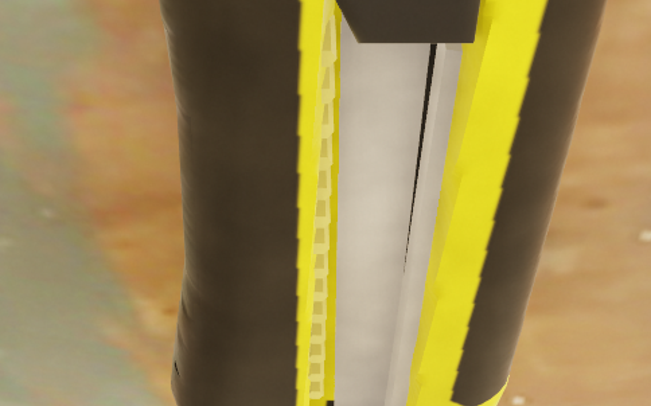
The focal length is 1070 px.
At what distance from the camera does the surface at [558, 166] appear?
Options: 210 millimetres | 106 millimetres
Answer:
106 millimetres
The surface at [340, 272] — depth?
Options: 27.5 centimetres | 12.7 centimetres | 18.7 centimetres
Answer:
12.7 centimetres
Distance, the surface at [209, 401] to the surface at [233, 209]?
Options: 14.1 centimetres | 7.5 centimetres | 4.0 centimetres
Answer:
4.0 centimetres
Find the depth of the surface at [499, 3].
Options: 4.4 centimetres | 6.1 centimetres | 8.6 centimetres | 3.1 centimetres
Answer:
8.6 centimetres
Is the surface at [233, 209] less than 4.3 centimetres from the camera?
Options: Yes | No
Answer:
No
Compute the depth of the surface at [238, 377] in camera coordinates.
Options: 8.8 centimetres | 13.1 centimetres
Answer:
13.1 centimetres
